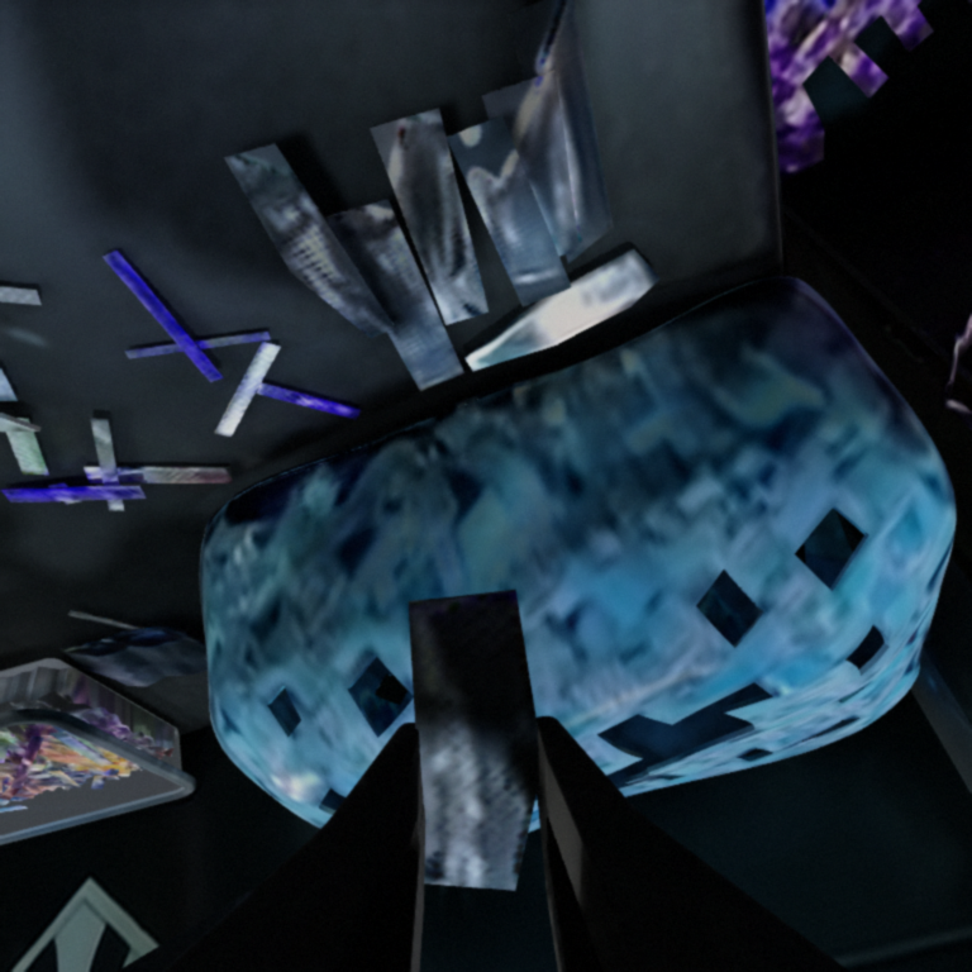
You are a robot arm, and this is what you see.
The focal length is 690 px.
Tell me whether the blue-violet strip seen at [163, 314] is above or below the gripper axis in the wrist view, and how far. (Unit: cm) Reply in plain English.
To line the gripper up with the blue-violet strip seen at [163, 314] in its own frame, it must move 5.7 cm up.
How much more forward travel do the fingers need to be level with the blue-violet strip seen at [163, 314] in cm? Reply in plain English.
Along where the gripper points, the separation between its tips and the blue-violet strip seen at [163, 314] is 10.0 cm.
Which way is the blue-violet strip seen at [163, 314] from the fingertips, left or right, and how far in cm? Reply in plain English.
To be in line with the blue-violet strip seen at [163, 314], the fingertips should slide 8.0 cm left.
